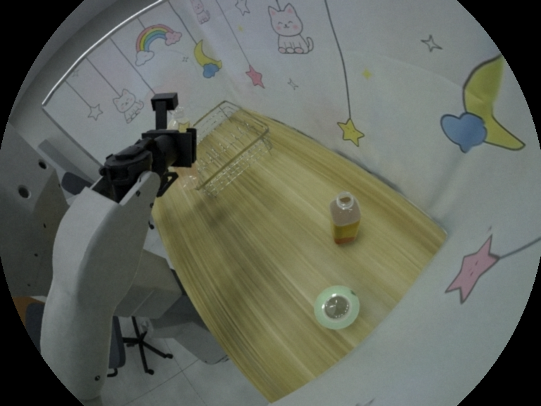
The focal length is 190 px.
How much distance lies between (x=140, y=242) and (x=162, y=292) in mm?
342

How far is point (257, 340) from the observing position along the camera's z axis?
1.208 ft

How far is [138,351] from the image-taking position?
1.102m

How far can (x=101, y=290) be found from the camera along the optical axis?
12.9 cm

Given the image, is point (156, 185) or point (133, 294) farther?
point (133, 294)

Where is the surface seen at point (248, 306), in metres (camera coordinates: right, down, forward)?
(-0.055, 0.255, 0.421)

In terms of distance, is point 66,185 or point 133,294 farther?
point 66,185

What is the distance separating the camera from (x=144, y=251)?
48.8 centimetres

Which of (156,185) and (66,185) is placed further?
(66,185)

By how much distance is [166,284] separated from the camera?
460 millimetres

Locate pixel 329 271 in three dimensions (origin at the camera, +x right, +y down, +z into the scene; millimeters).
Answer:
(136, 159, 405)

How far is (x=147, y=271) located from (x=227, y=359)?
734mm

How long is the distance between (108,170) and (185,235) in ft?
1.560

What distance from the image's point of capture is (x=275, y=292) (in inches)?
16.52

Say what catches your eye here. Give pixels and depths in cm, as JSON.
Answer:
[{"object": "tea bottle", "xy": [347, 218], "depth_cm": 30.9}, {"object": "green bottle", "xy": [327, 309], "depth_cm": 36.1}]

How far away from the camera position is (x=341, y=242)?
0.406 m

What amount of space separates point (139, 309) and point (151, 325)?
0.869 ft

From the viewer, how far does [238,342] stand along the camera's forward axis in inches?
14.85
